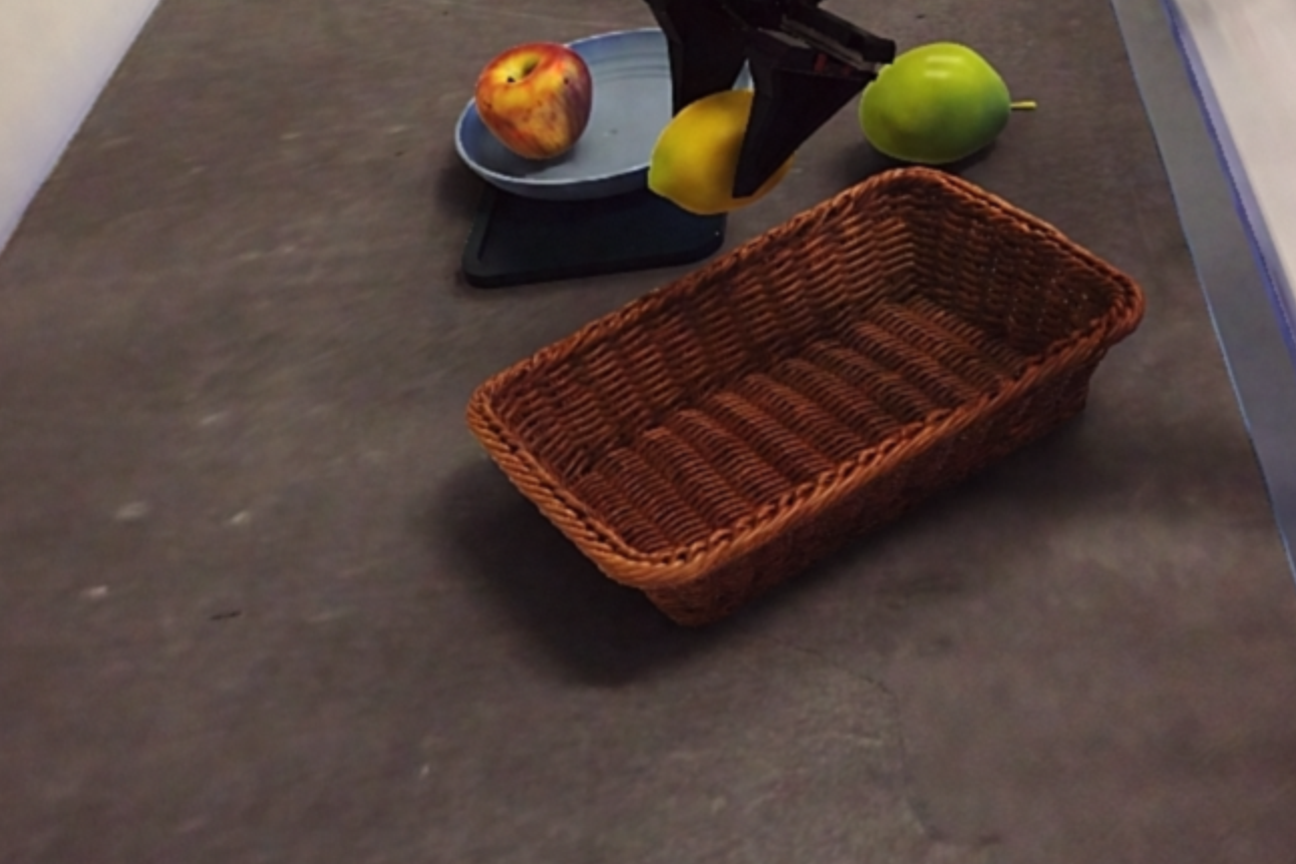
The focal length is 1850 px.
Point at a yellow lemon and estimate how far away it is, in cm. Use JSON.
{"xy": [693, 181], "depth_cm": 89.2}
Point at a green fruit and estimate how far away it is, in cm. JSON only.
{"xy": [949, 117], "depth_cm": 107.2}
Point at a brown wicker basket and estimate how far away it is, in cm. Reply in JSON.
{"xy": [885, 429], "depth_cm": 89.9}
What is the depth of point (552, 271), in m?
1.105
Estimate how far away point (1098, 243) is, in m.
1.013
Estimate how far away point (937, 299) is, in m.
0.979
